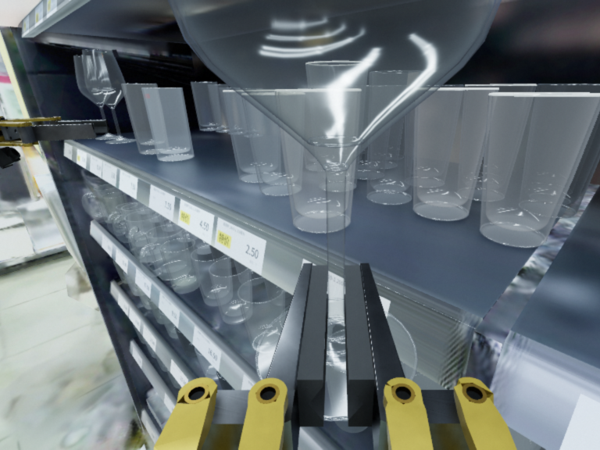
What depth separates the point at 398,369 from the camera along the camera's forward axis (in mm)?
94

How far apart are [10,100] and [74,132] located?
1.011 m

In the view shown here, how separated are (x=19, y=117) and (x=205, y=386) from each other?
5.168ft

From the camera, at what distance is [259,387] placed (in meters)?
0.088

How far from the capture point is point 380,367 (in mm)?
96

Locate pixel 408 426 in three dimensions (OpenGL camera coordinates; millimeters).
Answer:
(25, -46, -73)

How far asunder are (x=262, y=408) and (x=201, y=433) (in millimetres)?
14

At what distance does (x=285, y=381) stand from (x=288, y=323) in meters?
0.025

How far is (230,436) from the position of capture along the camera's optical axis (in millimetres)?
86

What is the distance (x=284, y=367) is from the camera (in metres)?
0.099

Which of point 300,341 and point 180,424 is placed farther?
point 300,341

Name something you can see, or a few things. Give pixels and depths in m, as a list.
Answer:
- clear glass (515, 165): 0.243 m

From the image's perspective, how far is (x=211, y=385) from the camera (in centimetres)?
9.0

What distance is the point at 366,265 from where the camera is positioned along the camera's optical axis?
152 mm

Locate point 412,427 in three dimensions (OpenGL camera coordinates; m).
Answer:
(0.026, -0.047, -0.073)

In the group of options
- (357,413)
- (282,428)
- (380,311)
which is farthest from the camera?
(380,311)

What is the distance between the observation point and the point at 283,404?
8.2 cm

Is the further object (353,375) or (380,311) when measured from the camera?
(380,311)
